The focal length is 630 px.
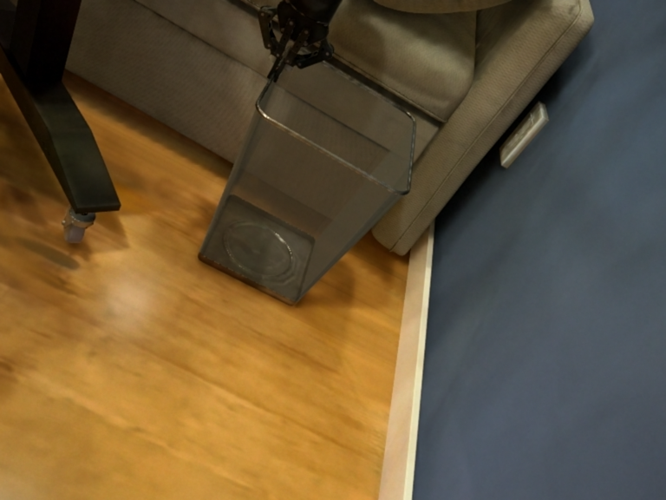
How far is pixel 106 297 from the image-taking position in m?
0.983

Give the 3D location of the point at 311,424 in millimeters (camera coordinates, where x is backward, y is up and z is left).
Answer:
(-1008, -281, 34)

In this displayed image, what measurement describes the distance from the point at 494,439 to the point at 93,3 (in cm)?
105.7

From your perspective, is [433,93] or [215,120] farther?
[215,120]

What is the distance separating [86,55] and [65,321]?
0.620m

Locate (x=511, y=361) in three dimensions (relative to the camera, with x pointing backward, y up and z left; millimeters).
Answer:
(-869, -155, -247)

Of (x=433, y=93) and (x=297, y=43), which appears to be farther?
(x=433, y=93)

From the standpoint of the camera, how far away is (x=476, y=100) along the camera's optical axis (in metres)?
1.166

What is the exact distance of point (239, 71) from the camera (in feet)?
4.040

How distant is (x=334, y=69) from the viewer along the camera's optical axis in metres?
1.112

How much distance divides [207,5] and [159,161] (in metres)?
0.316

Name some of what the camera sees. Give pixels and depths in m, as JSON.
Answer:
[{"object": "translucent grey bin", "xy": [349, 143], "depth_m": 1.189}]

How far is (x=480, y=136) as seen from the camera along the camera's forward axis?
1.195m

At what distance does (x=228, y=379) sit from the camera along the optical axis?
0.989 meters

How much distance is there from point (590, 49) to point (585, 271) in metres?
0.526

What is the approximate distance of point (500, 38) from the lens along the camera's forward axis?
46.71 inches

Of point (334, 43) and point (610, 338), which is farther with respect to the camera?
point (334, 43)

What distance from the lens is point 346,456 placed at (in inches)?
39.35
